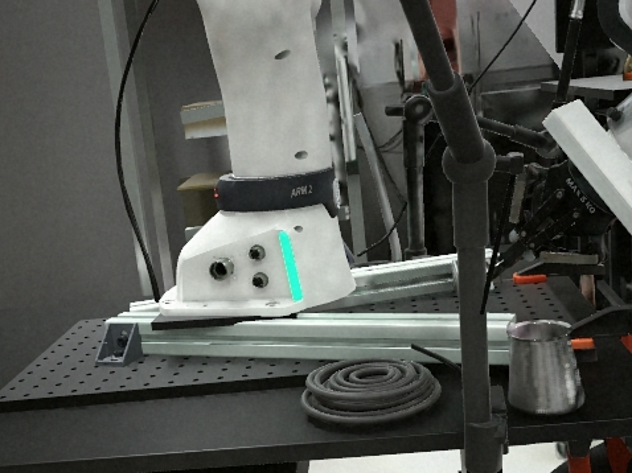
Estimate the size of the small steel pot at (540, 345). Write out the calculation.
Real size ≈ 8.5 cm
Edge pixels: (544, 319), (546, 415)
Size in pixels = √((546 - 544)² + (415 - 319)²) = 96 px
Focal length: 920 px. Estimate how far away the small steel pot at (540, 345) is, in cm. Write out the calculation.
Distance from the camera = focal length · real size / size in pixels = 920 · 8.5 / 96 = 81.5 cm
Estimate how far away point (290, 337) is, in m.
0.96
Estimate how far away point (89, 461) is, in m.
0.79
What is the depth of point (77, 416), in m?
0.90
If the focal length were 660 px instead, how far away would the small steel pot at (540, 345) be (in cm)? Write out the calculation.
Distance from the camera = focal length · real size / size in pixels = 660 · 8.5 / 96 = 58.4 cm
